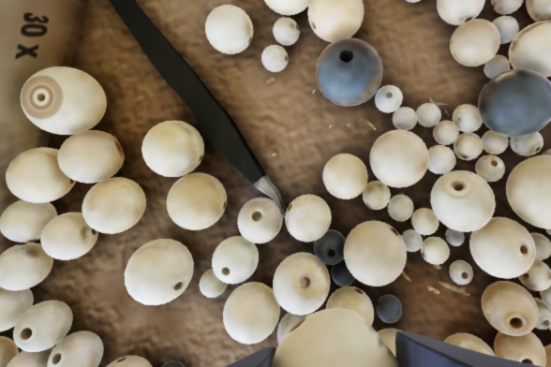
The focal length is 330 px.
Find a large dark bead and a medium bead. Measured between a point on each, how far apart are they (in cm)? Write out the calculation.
Large dark bead: pixel (512, 103), depth ≈ 12.7 cm
Medium bead: pixel (7, 268), depth ≈ 13.9 cm
Difference in the image plane ≈ 21.6 cm
Depth difference = 13.9 - 12.7 = 1.2 cm
Straight-line distance = √(difference in the image plane² + depth difference²) = √(21.6² + 1.2²) = 21.6 cm
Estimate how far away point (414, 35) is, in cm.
15.4
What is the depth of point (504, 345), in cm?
13.7
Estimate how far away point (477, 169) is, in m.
0.145
